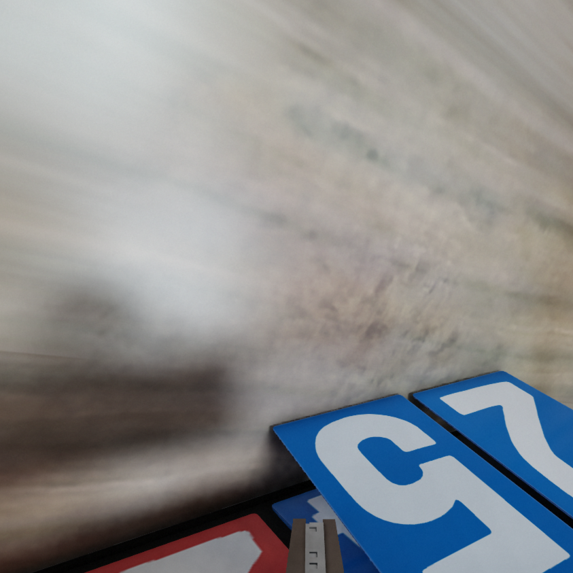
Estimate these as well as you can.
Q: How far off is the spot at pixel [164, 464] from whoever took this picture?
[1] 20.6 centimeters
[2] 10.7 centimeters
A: 1
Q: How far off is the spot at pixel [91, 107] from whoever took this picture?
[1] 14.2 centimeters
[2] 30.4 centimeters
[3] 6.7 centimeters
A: 1
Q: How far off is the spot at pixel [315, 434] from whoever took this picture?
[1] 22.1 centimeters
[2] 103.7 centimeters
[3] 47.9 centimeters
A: 1
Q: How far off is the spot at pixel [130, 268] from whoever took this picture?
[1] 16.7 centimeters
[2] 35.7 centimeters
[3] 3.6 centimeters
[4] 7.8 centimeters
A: 1
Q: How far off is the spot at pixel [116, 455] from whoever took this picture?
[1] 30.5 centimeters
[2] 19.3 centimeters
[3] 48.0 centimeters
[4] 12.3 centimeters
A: 2
